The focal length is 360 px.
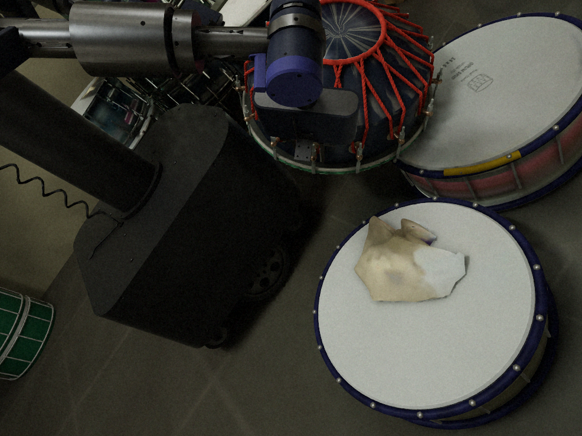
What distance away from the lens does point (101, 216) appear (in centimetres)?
112.3

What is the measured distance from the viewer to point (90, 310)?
1829 millimetres

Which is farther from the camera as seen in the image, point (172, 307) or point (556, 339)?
point (172, 307)

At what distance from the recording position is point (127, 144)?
1.45 metres

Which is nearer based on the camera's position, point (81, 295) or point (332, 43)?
point (332, 43)

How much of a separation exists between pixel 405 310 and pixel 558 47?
563 mm

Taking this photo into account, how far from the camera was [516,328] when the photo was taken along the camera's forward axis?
0.52 metres

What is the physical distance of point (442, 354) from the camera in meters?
0.56

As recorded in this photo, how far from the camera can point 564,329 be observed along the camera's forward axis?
0.61m

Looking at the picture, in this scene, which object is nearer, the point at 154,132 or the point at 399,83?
the point at 399,83

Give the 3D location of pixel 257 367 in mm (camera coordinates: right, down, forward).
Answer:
(-93, 411, 965)

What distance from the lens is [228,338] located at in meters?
1.07

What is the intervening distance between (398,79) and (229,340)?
83.6 centimetres

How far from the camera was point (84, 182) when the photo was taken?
87.9 cm

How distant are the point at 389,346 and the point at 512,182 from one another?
0.40 meters

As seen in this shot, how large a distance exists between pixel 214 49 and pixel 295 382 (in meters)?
0.76

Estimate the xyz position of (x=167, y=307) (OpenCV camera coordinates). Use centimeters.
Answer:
(-29.6, 21.4, 84.9)

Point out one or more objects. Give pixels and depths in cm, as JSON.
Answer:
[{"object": "blue rimmed drum", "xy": [401, 350], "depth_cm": 60.2}, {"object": "cream cloth", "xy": [420, 276], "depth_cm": 62.3}]
